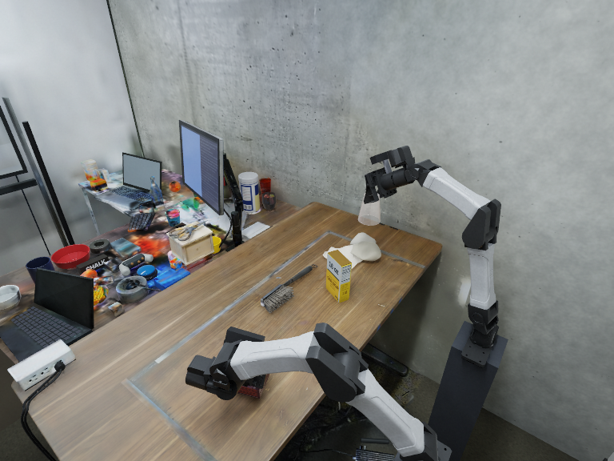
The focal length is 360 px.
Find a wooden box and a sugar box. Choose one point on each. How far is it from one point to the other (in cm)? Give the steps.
Wooden box: at (197, 246), depth ≈ 156.2 cm
Sugar box: at (342, 272), depth ≈ 125.8 cm
Difference in the image plane ≈ 60.2 cm
Depth difference = 156.2 − 125.8 = 30.4 cm
Total distance = √(difference in the image plane² + depth difference²) = √(60.2² + 30.4²) = 67.4 cm
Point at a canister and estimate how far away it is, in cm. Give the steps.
Position in the image: (246, 186)
Edge pixels: (247, 172), (250, 212)
Apparent size = √((250 − 247)² + (212 − 172)²) = 40 px
Real size ≈ 22.9 cm
Depth = focal length × real size ÷ apparent size = 360 × 22.9 ÷ 40 = 206.1 cm
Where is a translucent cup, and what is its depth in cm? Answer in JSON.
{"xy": [372, 218], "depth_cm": 133.0}
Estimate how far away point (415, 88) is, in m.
1.467
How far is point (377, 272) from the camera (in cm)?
148.6
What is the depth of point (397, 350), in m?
2.134
